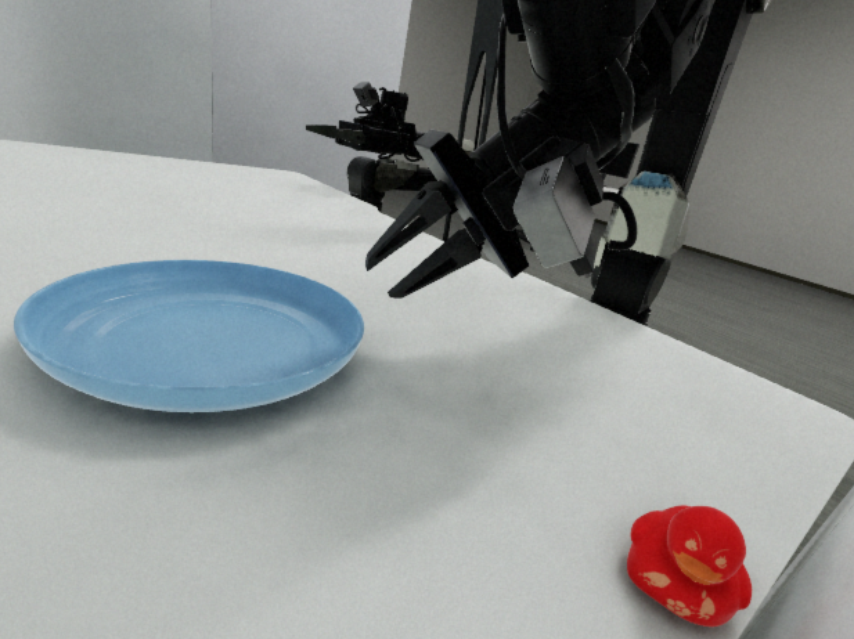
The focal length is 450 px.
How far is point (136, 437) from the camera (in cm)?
21.4
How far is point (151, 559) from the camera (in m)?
0.161
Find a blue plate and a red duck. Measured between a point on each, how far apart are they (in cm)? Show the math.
Blue plate: pixel (267, 313), depth ≈ 35.5 cm
Red duck: pixel (688, 551), depth ≈ 16.9 cm
Gap in the image plane ≈ 24.3 cm
Depth gap = 35.5 - 16.9 = 18.6 cm
Straight-line distance = sqrt(gap in the image plane^2 + depth gap^2) = sqrt(24.3^2 + 18.6^2) = 30.6 cm
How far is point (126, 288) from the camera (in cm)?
32.6
